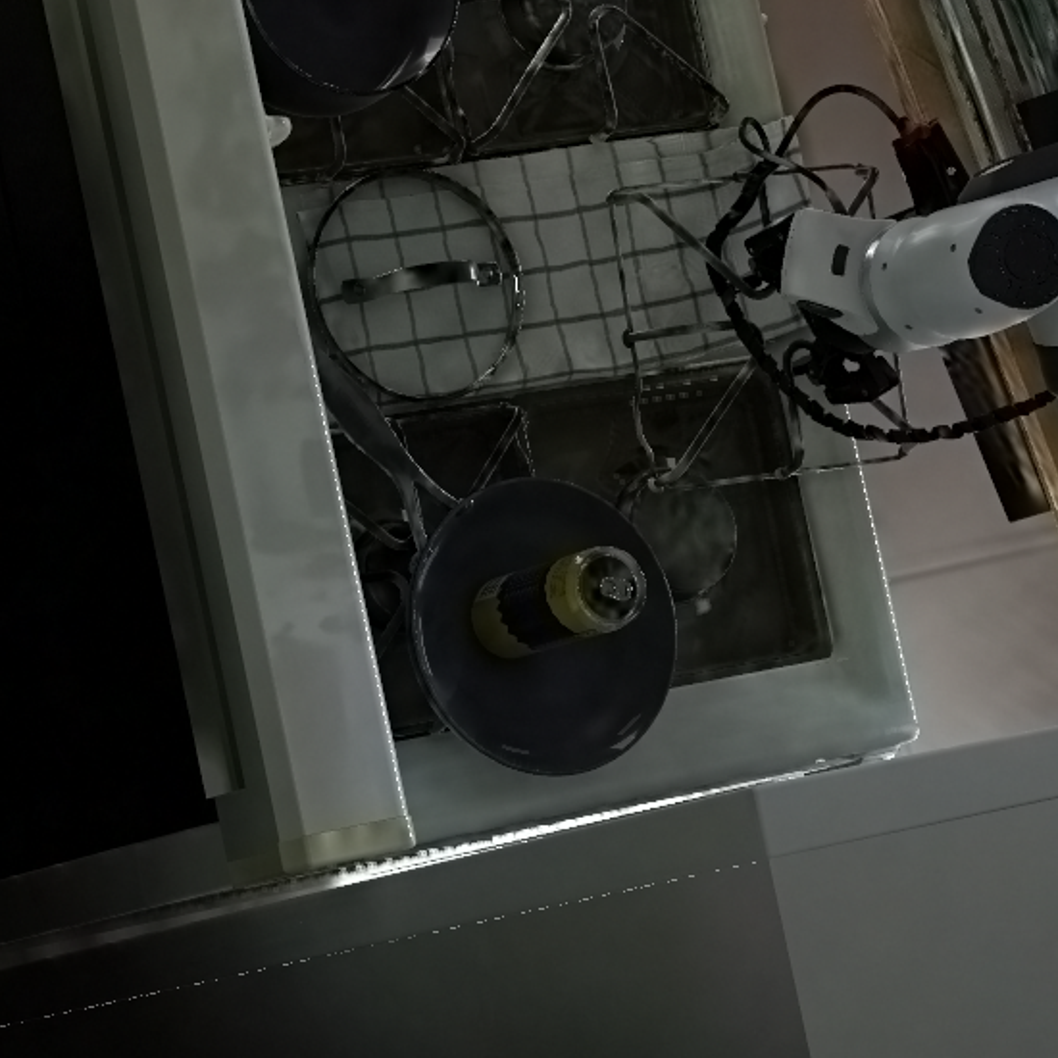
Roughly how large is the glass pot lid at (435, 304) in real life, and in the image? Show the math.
Real size ≈ 16.8 cm
Opposite edges: (333, 202), (500, 369)
Size in pixels = √((500 − 333)² + (369 − 202)²) = 236 px
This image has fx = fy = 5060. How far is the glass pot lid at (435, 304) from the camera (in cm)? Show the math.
Distance = focal length × real size / size in pixels = 5060 × 16.8 / 236 = 360.2 cm
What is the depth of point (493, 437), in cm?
357.1
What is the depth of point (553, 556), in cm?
351.0
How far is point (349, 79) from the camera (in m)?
3.506
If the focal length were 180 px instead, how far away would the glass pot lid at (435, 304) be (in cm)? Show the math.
Distance = focal length × real size / size in pixels = 180 × 16.8 / 236 = 12.8 cm
